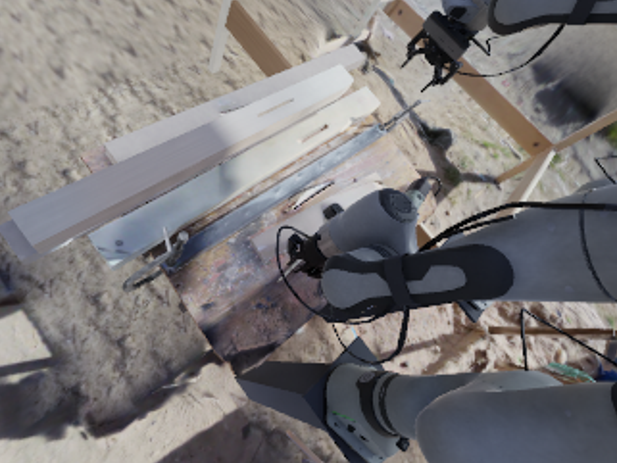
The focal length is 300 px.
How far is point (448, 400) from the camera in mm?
442

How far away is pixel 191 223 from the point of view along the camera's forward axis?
701 millimetres

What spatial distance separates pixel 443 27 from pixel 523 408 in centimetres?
79.1

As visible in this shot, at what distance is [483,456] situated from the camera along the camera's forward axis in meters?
0.38

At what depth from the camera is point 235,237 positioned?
0.75 m

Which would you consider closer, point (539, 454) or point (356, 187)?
point (539, 454)

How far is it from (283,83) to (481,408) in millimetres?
950

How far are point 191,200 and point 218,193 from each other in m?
0.07

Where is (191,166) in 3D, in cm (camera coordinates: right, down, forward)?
(-29.4, -15.5, 67.3)

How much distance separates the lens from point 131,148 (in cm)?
65.0

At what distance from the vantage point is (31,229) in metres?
0.45

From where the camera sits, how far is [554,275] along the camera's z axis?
1.106ft

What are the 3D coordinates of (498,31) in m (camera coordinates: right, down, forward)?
(0.354, -0.398, 0.735)

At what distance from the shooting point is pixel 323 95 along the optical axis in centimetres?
99.4

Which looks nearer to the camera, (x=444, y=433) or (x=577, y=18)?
(x=444, y=433)

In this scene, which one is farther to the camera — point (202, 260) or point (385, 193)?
point (202, 260)

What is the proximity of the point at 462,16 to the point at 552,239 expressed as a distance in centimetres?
69.8
